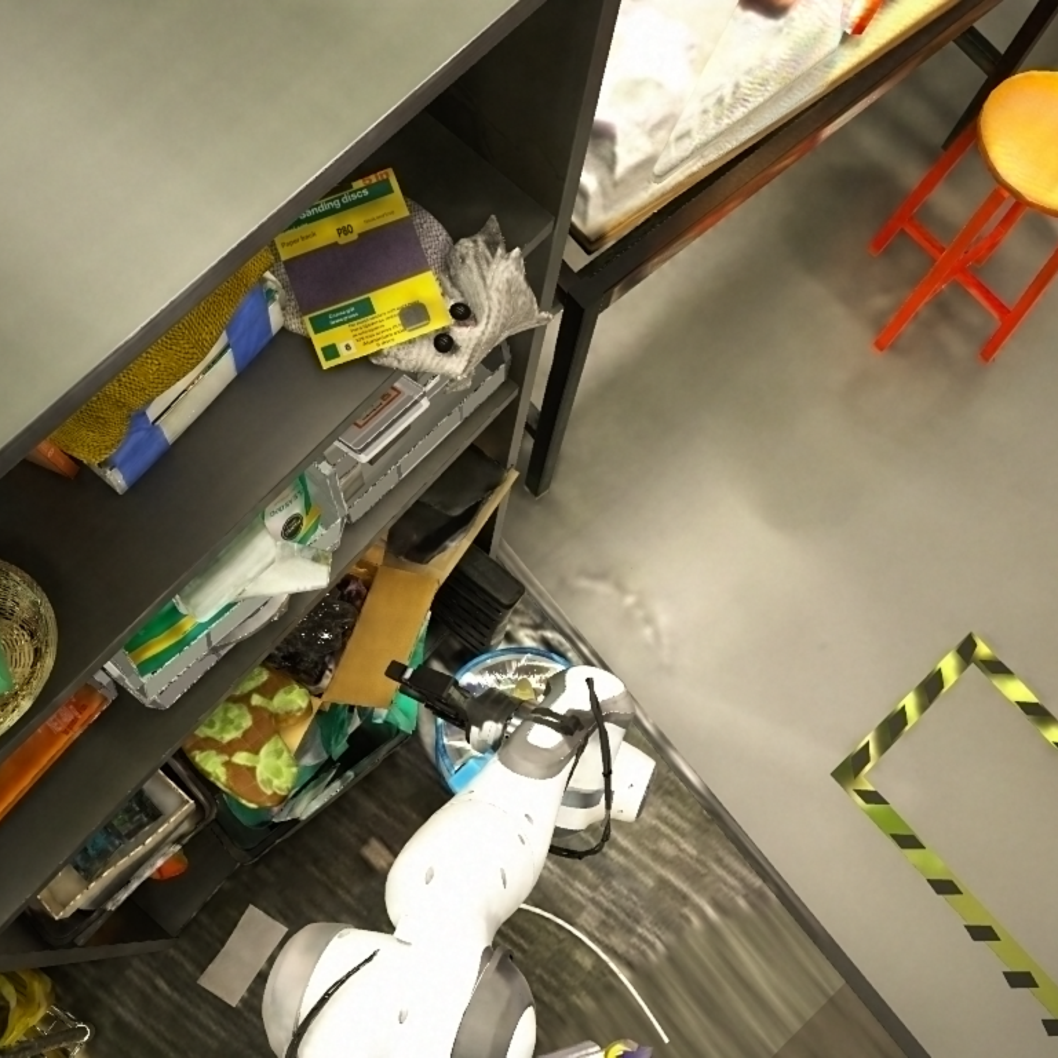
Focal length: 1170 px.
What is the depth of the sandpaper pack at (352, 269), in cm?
101.5
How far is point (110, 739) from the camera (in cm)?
126.7
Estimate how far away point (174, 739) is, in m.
1.276
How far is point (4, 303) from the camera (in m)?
0.620
